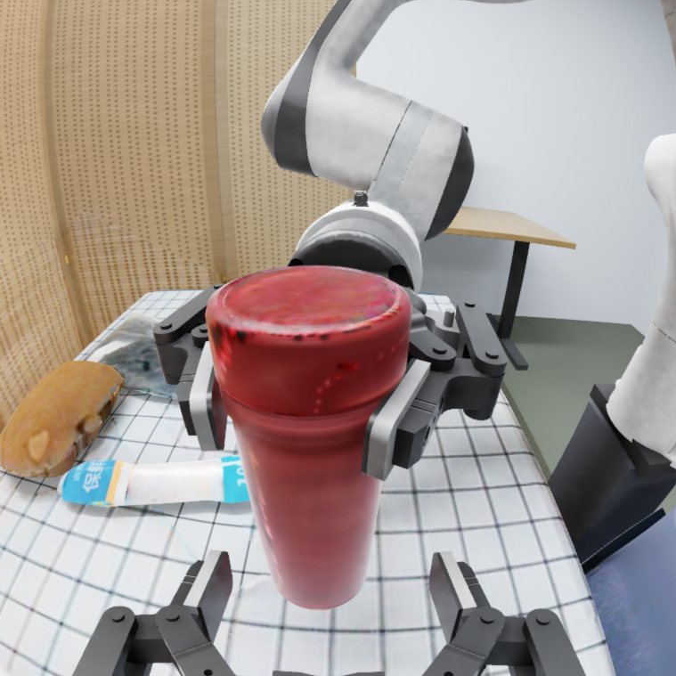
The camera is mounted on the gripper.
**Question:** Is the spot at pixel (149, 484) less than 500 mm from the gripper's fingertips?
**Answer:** Yes

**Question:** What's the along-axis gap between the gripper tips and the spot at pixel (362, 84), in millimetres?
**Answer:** Approximately 130 mm

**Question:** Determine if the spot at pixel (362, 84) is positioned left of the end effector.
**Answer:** No

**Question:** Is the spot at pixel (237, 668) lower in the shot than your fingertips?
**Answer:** Yes

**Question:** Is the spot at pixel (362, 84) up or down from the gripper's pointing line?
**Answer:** Up

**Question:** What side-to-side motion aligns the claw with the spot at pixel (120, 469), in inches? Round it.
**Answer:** Left: 8 in

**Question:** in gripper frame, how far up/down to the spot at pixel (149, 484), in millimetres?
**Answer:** Down: 52 mm

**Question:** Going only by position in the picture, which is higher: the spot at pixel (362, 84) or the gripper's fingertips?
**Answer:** The spot at pixel (362, 84)

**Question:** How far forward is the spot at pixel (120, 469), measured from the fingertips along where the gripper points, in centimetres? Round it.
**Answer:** Approximately 16 cm

